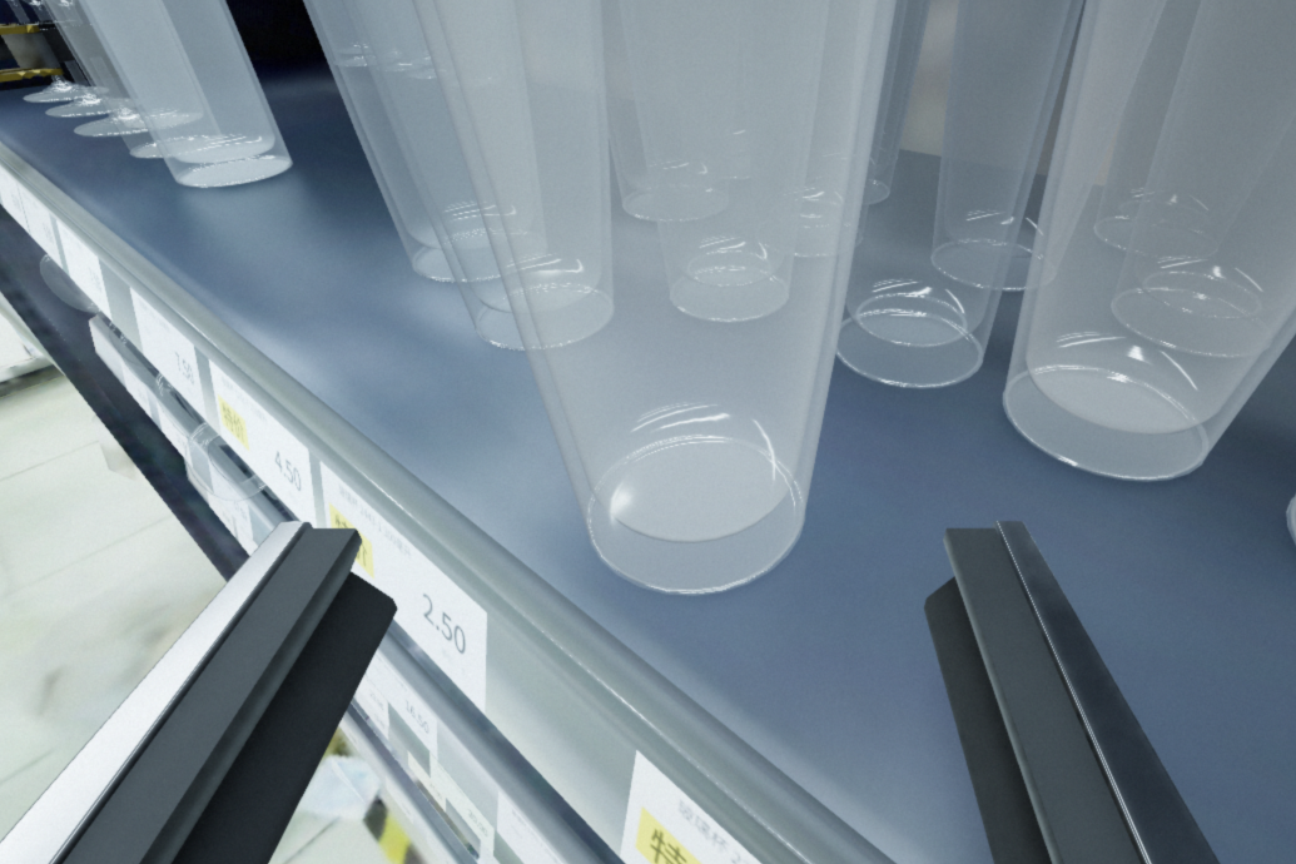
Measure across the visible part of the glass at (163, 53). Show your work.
Real size ≈ 7.4 cm
Edge pixels: (119, 77), (232, 16)
Apparent size = sqrt((232 - 119)^2 + (77 - 16)^2) = 128 px
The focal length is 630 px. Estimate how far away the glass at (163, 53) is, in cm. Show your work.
Distance from the camera = focal length * real size / apparent size = 630 * 7.4 / 128 = 36.4 cm
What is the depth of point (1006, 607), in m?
0.086
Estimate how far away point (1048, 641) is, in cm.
8.1
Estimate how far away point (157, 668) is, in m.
0.078
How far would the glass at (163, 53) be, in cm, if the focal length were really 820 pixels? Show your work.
Distance from the camera = focal length * real size / apparent size = 820 * 7.4 / 128 = 47.4 cm
